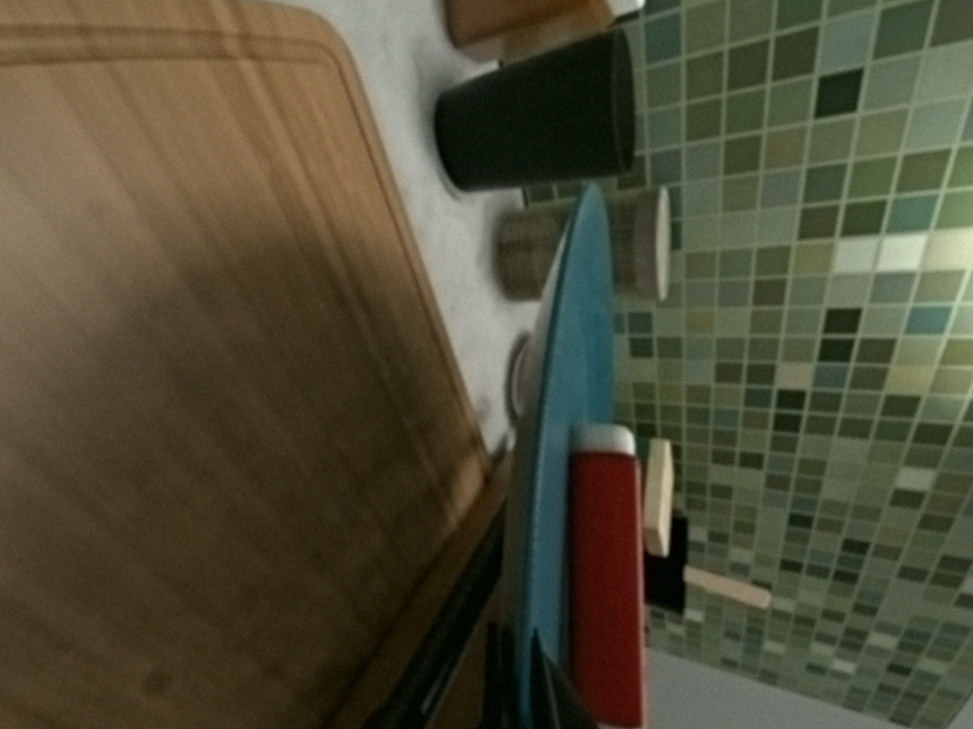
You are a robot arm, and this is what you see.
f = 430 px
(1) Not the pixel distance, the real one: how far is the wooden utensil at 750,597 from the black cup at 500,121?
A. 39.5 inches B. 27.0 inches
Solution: B. 27.0 inches
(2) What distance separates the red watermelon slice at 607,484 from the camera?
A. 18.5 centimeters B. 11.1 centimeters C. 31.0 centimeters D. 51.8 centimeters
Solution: A. 18.5 centimeters
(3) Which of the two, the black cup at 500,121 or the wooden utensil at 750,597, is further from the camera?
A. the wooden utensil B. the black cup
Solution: A. the wooden utensil
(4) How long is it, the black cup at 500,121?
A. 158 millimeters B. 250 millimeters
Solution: A. 158 millimeters
